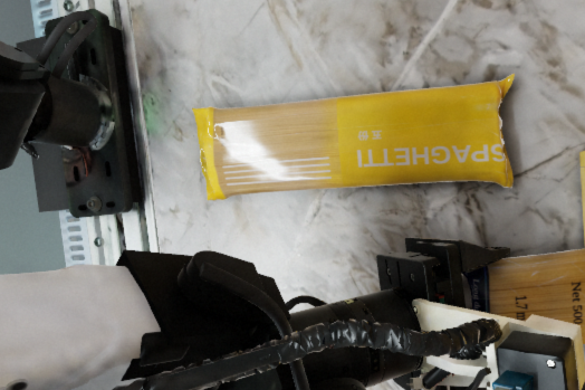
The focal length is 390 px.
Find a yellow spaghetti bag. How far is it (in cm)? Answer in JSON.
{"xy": [259, 157], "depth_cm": 34.4}
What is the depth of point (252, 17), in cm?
36.6
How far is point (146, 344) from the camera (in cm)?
14.5
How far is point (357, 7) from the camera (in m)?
0.34
